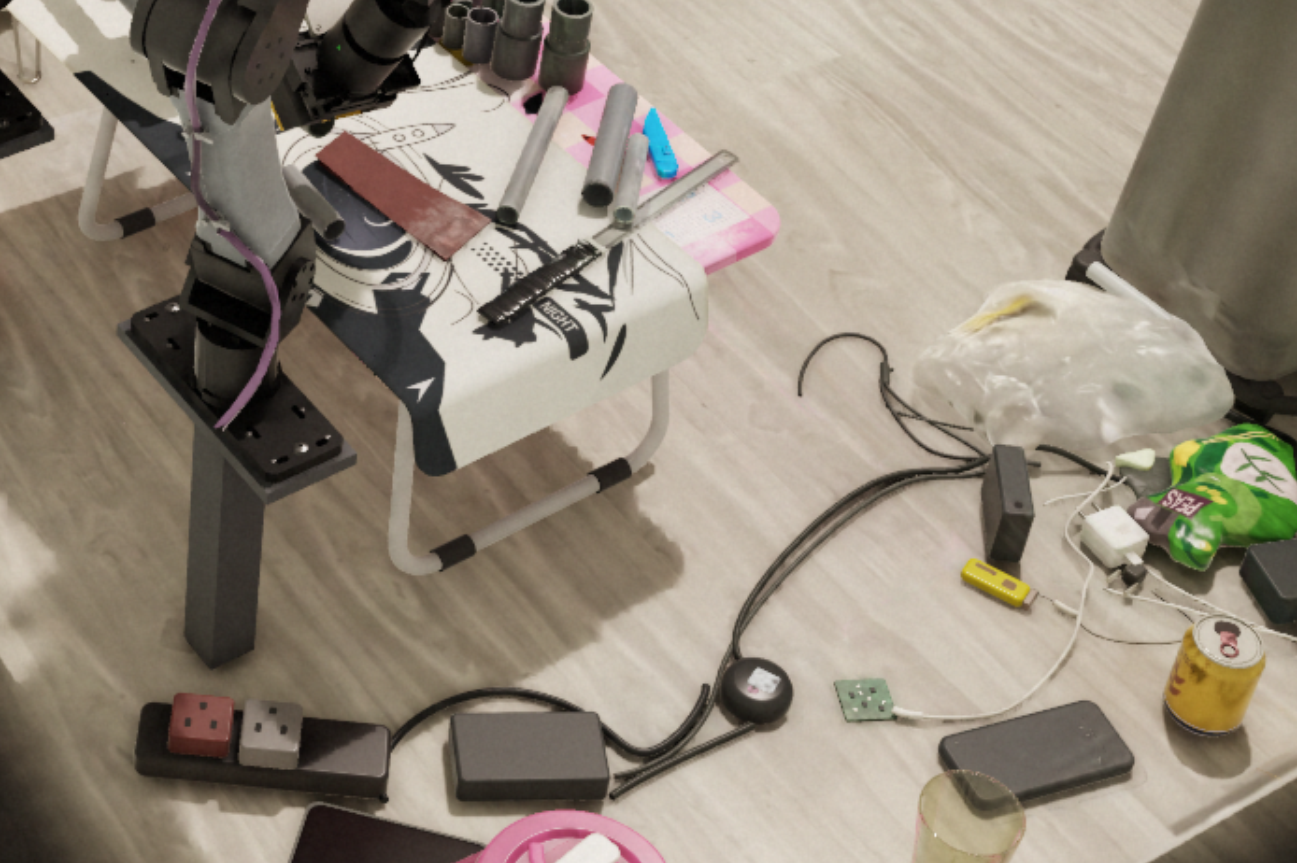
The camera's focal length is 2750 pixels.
Q1. Find the distance between the plastic bag at 1086,376 and the camera. I need it in meters. Use a full sentence.
A1. The plastic bag at 1086,376 sits 2.51 m from the camera.

Q2. Please report the distance between the lens and the green snack bag at 1254,466. I need it in meters. Use a full sentence.
A2. The distance from the camera to the green snack bag at 1254,466 comes out to 2.46 m.

